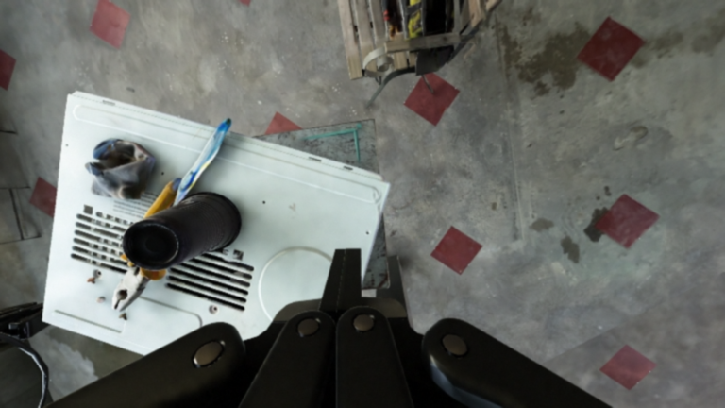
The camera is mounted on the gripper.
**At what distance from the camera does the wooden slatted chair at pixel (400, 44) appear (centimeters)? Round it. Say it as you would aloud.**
Sixty-nine centimetres

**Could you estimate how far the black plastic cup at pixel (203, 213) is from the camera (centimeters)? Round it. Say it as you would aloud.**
Twenty-three centimetres

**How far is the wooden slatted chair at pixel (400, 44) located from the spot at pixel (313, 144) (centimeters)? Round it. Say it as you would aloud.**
Forty-four centimetres

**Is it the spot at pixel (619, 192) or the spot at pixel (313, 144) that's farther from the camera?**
The spot at pixel (619, 192)

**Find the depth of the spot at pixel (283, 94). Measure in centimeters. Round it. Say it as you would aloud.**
One hundred thirty-five centimetres

